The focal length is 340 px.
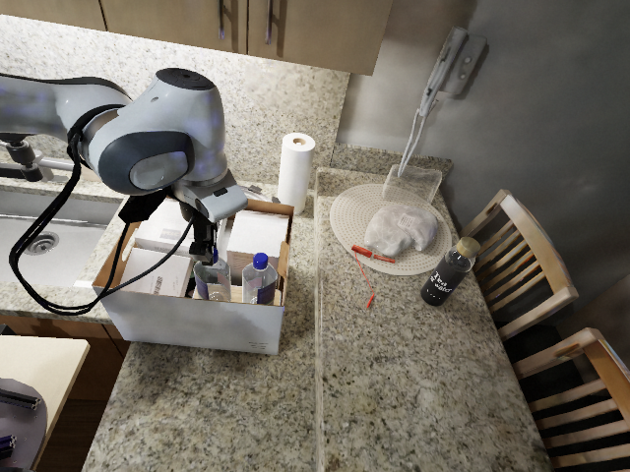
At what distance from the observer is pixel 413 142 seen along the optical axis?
125.3 centimetres

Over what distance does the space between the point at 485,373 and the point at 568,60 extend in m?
0.974

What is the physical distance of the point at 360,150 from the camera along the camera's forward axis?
4.131 ft

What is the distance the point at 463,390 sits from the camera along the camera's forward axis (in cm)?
79.3

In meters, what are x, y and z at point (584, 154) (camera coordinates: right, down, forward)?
(1.026, -0.310, 1.289)

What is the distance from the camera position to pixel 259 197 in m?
1.222

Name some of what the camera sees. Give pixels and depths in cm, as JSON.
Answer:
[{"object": "bar chair", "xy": [546, 254], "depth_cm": 105.5}, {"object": "dark bottle", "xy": [450, 262], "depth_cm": 82.8}, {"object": "round placemat", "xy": [352, 230], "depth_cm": 109.4}, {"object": "white box", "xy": [259, 325], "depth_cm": 76.9}]

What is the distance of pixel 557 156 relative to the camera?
4.252 ft

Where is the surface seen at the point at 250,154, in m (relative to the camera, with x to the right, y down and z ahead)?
(-0.243, -0.306, 1.275)

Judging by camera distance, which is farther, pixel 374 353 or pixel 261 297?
pixel 374 353

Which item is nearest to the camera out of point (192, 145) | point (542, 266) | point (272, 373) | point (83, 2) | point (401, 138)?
point (192, 145)

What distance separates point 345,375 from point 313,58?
710mm

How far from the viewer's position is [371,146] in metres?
1.266

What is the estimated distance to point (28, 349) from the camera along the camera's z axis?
80.0cm

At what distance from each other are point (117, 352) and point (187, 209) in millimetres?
846

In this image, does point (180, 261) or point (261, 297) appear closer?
point (261, 297)

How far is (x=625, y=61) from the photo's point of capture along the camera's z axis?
1043mm

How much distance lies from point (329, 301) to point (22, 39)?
3.847 ft
